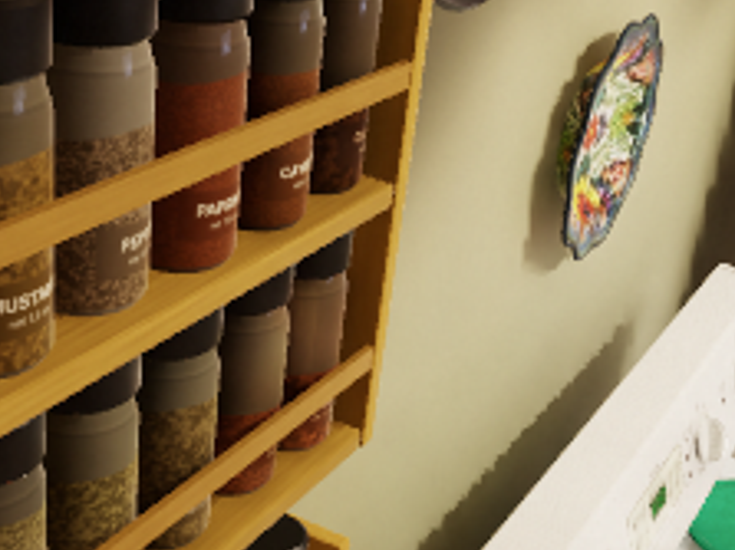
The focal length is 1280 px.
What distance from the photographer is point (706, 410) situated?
4.122ft

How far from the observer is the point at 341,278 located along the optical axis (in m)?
0.55

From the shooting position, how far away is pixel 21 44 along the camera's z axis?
335 millimetres

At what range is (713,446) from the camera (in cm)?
122.3

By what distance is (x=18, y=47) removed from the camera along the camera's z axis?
335mm

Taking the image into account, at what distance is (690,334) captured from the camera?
130.0 cm

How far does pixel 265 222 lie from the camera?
48.3 centimetres

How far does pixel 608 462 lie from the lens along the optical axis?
106.3cm

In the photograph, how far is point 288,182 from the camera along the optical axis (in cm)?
48.0
